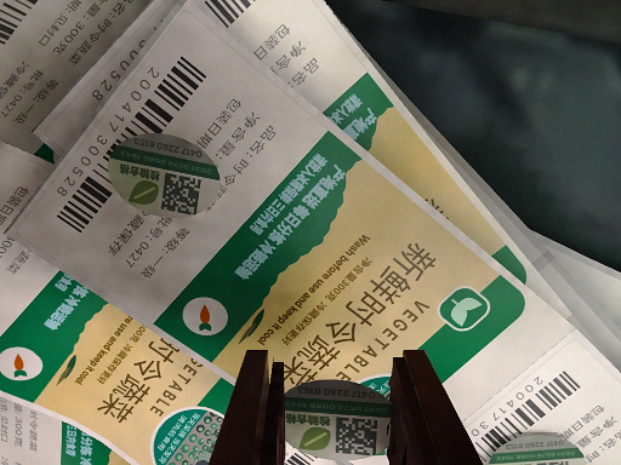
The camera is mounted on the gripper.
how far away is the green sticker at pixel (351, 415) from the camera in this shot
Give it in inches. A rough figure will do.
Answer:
3 inches
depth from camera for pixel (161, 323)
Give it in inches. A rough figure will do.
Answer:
4 inches
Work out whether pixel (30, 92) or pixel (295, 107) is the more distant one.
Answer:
pixel (30, 92)
